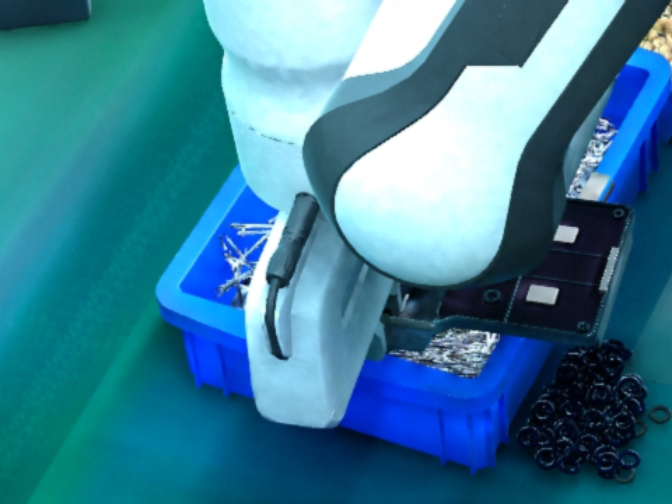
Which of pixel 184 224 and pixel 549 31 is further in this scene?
pixel 184 224

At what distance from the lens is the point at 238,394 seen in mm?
1462

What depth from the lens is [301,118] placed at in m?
1.177

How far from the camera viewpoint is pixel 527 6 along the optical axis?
0.993 m

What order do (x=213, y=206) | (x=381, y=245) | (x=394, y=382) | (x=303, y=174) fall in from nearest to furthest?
(x=381, y=245)
(x=303, y=174)
(x=394, y=382)
(x=213, y=206)

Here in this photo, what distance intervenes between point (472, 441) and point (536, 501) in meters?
0.043

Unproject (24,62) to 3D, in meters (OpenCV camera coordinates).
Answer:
(-0.177, -0.108, 1.647)

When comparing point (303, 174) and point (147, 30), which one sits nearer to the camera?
point (303, 174)

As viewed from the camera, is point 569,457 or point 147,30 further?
point 147,30

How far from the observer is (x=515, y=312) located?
1319 millimetres

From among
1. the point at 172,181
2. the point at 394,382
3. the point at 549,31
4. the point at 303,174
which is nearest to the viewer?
the point at 549,31

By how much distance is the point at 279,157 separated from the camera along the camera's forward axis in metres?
1.196

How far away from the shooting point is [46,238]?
1.550 m

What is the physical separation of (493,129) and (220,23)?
17.1cm

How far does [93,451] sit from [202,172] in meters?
0.197

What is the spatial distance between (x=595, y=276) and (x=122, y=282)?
0.992 ft

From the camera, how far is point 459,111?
103.0cm

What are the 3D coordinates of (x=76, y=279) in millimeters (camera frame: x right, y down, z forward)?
(-137, 14, 1528)

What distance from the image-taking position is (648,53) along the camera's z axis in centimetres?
150.0

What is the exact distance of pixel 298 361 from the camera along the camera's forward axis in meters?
1.204

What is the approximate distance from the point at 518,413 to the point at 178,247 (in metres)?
0.217

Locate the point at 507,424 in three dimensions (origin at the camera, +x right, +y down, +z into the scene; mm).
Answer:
(84, 84, 1412)

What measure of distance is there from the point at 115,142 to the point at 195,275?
18.4 cm
